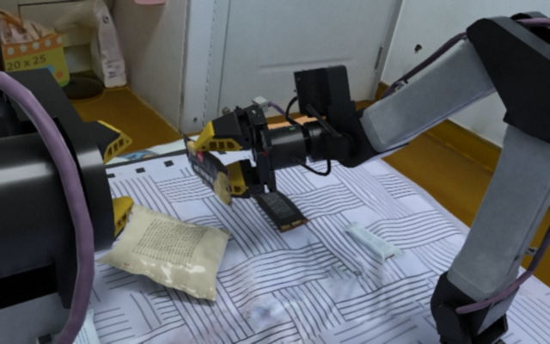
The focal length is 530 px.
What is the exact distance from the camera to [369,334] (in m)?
0.705

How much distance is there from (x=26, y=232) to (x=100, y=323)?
0.490 meters

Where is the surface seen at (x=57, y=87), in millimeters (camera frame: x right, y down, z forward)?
(-115, -45, 278)

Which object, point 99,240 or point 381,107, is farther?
point 381,107

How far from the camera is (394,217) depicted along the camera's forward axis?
36.92 inches

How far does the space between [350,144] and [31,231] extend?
1.517 ft

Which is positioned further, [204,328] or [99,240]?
[204,328]

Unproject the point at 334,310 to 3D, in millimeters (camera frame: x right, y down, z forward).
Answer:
(83, 193, 730)

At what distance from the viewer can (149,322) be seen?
0.675 m

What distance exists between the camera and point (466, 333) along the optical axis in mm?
573

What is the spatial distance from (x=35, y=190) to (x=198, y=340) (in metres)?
0.483

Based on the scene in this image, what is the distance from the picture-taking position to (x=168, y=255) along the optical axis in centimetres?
72.3

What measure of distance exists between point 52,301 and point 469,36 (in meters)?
0.408

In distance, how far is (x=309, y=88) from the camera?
2.267 feet

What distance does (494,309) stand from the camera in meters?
0.565

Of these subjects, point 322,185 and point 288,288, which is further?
point 322,185

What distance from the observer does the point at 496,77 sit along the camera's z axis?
0.468 metres
